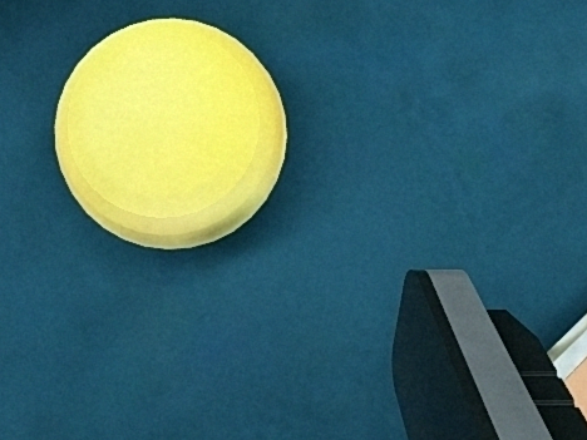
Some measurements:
Q: what is distance of the yellow ball @ 176,88 to the camera
Round it.
A: 11 cm
Q: what is distance of the point at 210,129 to the camera
Round it.
A: 11 cm
Q: what is distance of the point at 474,183 to the camera
Round it.
A: 17 cm
Q: what is distance of the point at 243,99 to the camera
Round it.
A: 12 cm
Q: what is distance of the point at 317,387 to the camera
Round it.
A: 16 cm
Q: what is distance of the point at 193,122 to the camera
Round it.
A: 11 cm
